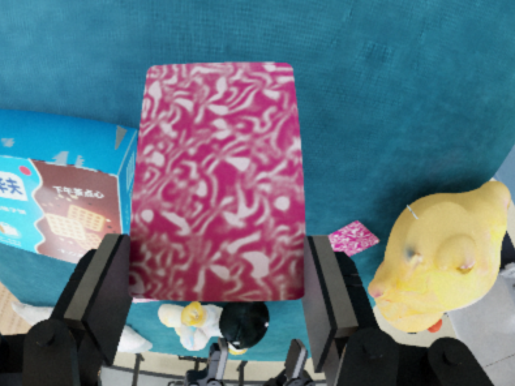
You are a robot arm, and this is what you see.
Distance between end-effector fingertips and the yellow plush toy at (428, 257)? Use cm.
Approx. 18.8cm

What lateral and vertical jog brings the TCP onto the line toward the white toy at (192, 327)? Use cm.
Left: 5.9cm / down: 30.9cm

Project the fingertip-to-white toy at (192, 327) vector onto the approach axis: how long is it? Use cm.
Approx. 19.1cm

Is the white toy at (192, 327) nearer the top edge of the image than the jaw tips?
No

